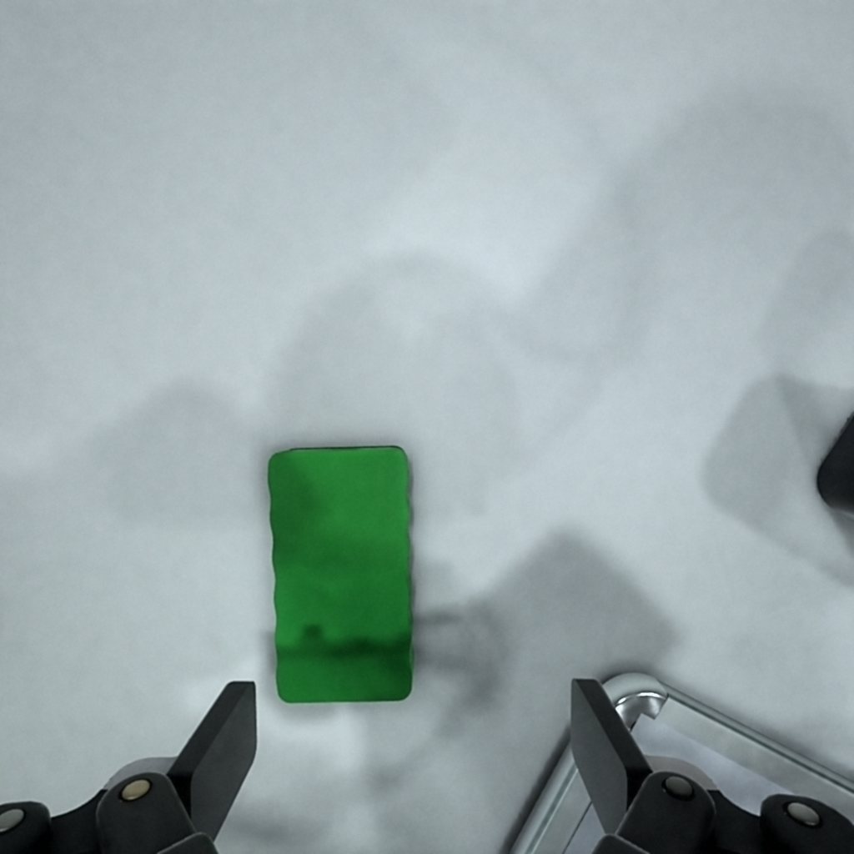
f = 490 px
The green eraser seen at (349, 584): nearer than 2 cm to the end effector's fingertips? Yes or no?
Answer: No
How far would my fingertips travel in a straight line to get to the point at (384, 625)? Answer in centimetres.
Answer: Around 5.2 cm
Tell me the along-axis distance from the gripper's tips to the point at (333, 282). Answer in centimetres.
Answer: Around 7.3 cm
Starting from the current fingertip position, how should the arm move in the gripper frame to reach the point at (91, 315)? Answer in centimetres.
Answer: Left: 14.4 cm, then up: 12.4 cm, then forward: 7.3 cm
